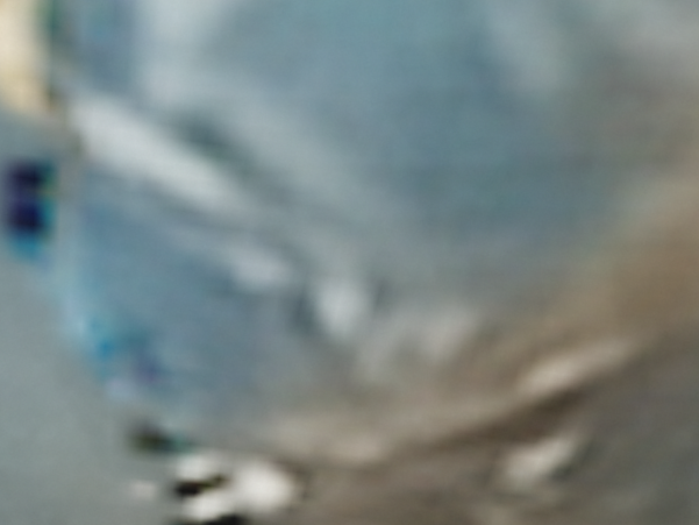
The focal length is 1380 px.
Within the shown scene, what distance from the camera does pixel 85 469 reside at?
7.1cm

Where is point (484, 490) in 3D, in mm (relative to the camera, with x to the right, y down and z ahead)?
(7, 12, 72)

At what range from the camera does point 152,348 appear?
0.065 metres

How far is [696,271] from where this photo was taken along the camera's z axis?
0.061 m

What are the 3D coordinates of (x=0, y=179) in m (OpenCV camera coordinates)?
(-0.014, -0.003, 0.058)

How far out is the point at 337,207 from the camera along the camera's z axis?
59mm

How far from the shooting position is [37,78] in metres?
0.055

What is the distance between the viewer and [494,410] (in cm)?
6.8

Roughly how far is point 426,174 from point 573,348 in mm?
13

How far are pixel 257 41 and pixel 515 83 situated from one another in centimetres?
1.0

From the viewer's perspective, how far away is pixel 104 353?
0.065 metres

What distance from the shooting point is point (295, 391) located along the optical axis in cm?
6.7

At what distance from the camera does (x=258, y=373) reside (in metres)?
0.066

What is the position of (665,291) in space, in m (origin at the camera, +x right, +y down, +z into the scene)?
(0.014, 0.001, 0.062)
